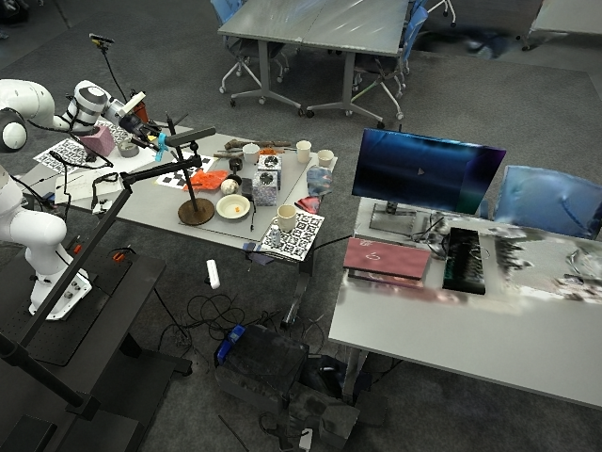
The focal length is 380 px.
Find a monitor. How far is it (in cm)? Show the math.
Position in the image: (414, 183)
Edge pixels: (354, 176), (483, 197)
Apparent size = sqrt((483 - 354)^2 + (197 - 176)^2) = 131 px
Actual size: about 52.2 cm
Distance from the camera = focal length * actual size / apparent size = 380 * 52.2 / 131 = 151.4 cm
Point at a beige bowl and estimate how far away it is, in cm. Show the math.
Position in the image: (226, 209)
Edge pixels: (216, 206), (249, 206)
Apparent size = 249 - 216 = 33 px
Actual size: about 15.7 cm
Distance from the camera = focal length * actual size / apparent size = 380 * 15.7 / 33 = 180.8 cm
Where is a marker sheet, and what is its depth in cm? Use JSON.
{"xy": [301, 233], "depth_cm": 173.6}
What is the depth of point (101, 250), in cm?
160.6
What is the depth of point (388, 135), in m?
1.440
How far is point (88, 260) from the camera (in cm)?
155.7
